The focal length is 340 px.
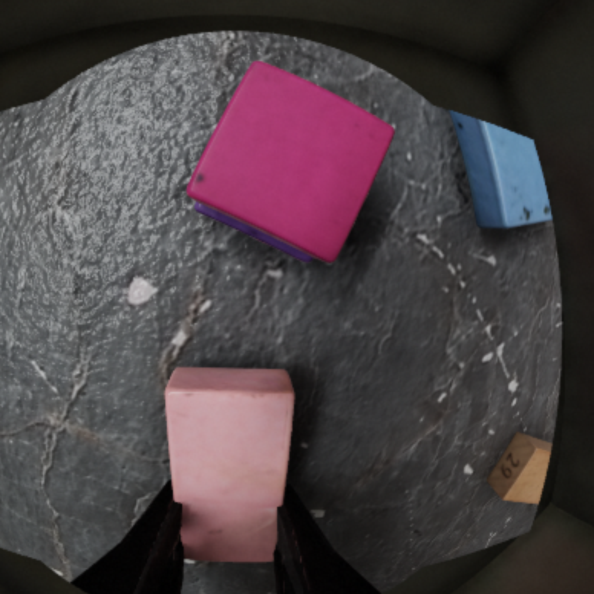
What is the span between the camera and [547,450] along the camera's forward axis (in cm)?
10.3

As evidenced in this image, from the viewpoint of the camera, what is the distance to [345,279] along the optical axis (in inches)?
3.73

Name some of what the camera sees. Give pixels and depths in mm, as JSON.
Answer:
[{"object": "magenta wood cube", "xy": [299, 189], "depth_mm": 59}, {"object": "pink wood block", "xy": [230, 418], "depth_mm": 72}]

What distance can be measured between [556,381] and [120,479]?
0.574 feet

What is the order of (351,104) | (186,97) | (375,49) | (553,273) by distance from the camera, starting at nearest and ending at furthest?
(375,49) → (351,104) → (186,97) → (553,273)

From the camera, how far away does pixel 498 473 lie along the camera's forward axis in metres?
0.113

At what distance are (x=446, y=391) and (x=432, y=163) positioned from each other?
0.235 feet

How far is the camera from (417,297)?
0.099 meters

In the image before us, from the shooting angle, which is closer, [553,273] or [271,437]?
[271,437]

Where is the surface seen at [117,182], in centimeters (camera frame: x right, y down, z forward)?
(-4.8, -3.2, 8.1)

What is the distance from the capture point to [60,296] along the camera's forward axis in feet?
0.275

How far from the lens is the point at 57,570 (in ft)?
0.333

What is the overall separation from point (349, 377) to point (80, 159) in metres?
0.101

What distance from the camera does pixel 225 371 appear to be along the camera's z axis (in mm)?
82

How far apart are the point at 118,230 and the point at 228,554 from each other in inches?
3.92

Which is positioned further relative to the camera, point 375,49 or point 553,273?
point 553,273

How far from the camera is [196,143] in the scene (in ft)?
0.272

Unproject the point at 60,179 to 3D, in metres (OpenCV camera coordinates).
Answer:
(-0.066, -0.036, 0.078)
